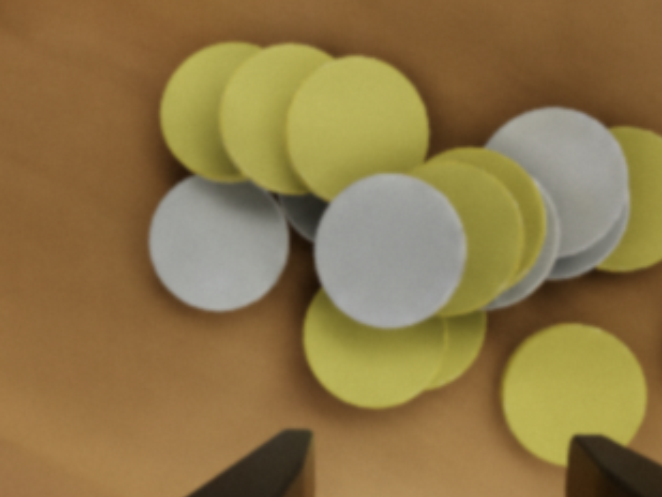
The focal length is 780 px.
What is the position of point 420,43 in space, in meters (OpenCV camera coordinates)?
(0.018, -0.041, 0.162)

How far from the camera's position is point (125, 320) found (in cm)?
16.4

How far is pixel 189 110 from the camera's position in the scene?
0.159m

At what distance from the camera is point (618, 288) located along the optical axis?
158 mm

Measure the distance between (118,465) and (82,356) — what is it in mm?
24

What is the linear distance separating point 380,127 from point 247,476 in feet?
0.277

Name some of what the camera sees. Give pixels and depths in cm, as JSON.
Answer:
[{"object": "round flat disc", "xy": [213, 223], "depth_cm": 16.0}]

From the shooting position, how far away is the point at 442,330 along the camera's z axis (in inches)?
5.98

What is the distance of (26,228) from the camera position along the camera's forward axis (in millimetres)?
167

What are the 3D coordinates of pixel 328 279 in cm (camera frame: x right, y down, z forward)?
(0.0, 0.6, 14.7)

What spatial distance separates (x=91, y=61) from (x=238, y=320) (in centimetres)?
6.2

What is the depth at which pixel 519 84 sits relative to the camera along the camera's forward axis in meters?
0.161

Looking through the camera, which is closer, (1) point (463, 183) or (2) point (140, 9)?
(1) point (463, 183)

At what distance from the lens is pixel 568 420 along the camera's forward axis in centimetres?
15.3

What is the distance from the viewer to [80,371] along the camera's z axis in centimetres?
16.5

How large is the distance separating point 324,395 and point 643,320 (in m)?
0.067

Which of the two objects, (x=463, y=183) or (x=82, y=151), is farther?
(x=82, y=151)

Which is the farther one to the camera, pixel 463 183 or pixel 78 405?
pixel 78 405
